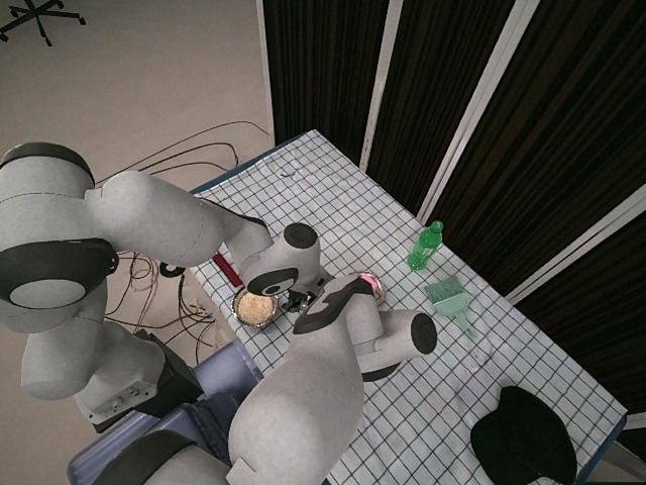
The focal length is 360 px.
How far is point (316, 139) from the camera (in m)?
1.465
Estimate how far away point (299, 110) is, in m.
1.615
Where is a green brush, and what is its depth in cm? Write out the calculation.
Pixel: (455, 307)
Edge pixels: (439, 282), (472, 337)
Span in the image = √((472 − 439)² + (337 − 282)²) = 64 px
Actual span ≈ 18.8 cm
Distance = focal length × actual span ÷ span in the image = 360 × 18.8 ÷ 64 = 105.8 cm
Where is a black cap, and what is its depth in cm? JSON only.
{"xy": [511, 447], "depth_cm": 89.5}
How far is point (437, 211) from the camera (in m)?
1.533
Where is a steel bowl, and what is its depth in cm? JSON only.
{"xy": [244, 290], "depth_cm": 107.6}
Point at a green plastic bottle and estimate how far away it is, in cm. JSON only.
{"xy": [418, 262], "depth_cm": 111.8}
